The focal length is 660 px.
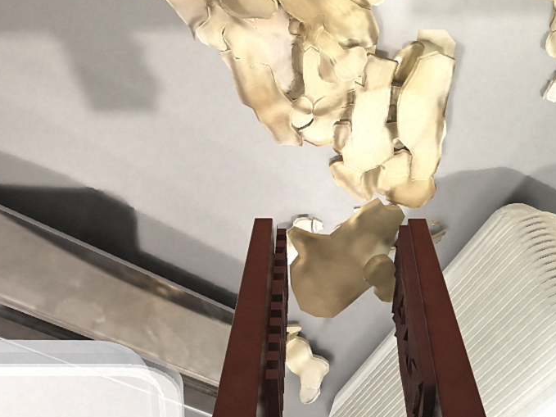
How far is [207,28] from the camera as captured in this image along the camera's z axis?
284mm

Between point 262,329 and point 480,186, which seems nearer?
point 262,329

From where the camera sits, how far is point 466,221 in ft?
1.169

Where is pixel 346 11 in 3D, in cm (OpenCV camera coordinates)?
(2.9, -8.2, 27.6)

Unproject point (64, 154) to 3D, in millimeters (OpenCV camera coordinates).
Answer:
(-102, -26, 323)

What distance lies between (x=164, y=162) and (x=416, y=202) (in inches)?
5.14

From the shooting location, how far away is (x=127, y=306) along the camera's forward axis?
0.321m

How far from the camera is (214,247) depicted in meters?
0.362

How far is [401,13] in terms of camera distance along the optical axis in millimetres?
285

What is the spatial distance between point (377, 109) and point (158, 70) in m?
0.099

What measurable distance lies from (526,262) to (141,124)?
0.614ft

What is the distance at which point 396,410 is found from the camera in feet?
1.109

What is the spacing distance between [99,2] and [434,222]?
0.198 metres

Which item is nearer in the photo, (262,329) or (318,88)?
(262,329)

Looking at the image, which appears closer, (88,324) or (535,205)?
(88,324)

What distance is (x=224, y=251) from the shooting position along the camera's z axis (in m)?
0.364

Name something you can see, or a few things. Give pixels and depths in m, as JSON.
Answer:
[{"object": "mushroom slice", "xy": [355, 264], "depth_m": 0.147}]

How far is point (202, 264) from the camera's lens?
369 mm
